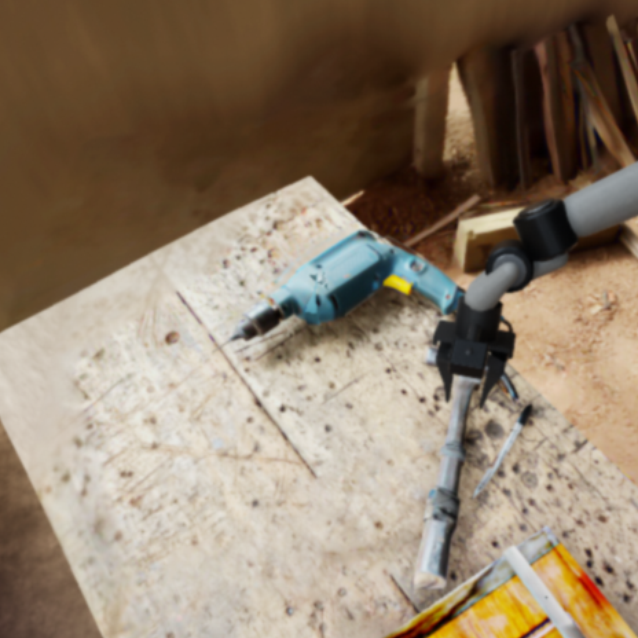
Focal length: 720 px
<question>how far is it pixel 436,525 to the blue power drill at 366,271
(Unit: mm)</question>
<answer>around 390 mm</answer>
<question>From the camera, how far is the blue power drill at 366,271? (Unit: mm)</question>
<answer>around 1070 mm</answer>
<question>Compute the norm of the vector from pixel 502,266 to pixel 626,157. (Unit: mm)</question>
<answer>around 1561 mm</answer>
<question>Can you measure pixel 487,321 to pixel 366,260? (Unit: mm)</question>
<answer>around 256 mm</answer>
<question>What distance separates pixel 607,124 from the camera? (Unit: mm)</question>
<answer>around 2206 mm</answer>
<question>Please tell me the depth of pixel 369,239 as seen from the camera. (Unit: mm)</question>
<answer>around 1103 mm</answer>
